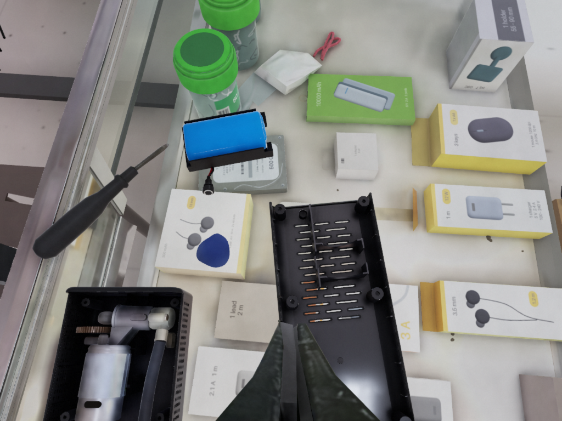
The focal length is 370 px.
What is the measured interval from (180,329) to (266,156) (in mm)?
162

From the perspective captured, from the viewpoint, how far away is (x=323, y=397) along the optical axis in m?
0.070

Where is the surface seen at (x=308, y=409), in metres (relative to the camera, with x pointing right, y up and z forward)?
(0.005, -0.036, 0.067)

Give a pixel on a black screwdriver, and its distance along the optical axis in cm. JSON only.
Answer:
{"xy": [46, 243], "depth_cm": 28.8}

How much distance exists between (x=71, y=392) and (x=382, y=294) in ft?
0.770

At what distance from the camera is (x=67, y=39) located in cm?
134.8

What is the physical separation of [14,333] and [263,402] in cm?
30.1

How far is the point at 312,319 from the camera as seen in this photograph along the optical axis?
0.282 m

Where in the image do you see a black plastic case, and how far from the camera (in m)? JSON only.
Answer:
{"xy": [381, 364], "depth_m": 0.270}

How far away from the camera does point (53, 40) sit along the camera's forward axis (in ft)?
4.418

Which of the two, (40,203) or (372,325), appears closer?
(372,325)

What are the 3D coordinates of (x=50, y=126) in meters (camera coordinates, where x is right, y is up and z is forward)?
(-0.765, 0.280, 1.220)

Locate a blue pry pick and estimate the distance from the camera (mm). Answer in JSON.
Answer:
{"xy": [215, 254], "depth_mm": 301}

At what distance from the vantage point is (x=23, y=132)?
47.77 inches

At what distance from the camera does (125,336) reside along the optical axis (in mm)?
257

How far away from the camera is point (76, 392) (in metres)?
0.252

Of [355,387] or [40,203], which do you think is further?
[40,203]

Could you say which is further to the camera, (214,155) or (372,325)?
(214,155)

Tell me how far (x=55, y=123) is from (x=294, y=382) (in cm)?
141.4

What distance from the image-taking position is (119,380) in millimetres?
245

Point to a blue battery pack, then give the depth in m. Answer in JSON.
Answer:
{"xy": [204, 146], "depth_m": 0.312}
